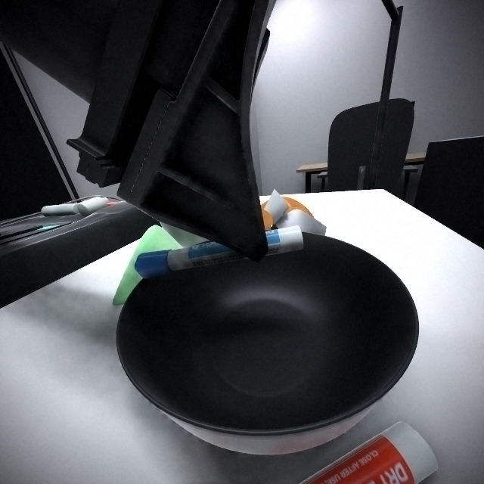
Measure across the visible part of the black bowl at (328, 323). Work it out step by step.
Physical size: about 13.5 cm
Opposite edges: (137, 389), (415, 307)
Size in pixels = sqrt((415 - 137)^2 + (389 - 307)^2) = 290 px
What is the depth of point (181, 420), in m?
0.060
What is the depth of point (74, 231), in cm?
38.4
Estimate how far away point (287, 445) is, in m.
0.061
